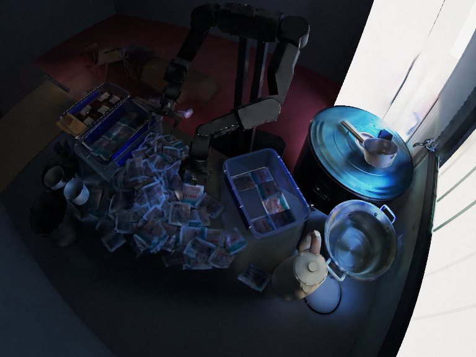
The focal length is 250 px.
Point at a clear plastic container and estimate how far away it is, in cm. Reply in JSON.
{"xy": [253, 161], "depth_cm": 109.3}
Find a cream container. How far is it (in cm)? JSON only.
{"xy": [310, 265], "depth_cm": 66.8}
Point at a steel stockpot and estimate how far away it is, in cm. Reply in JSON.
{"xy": [365, 254], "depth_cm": 93.6}
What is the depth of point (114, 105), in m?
1.218
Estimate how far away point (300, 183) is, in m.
1.370
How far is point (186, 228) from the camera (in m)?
0.943
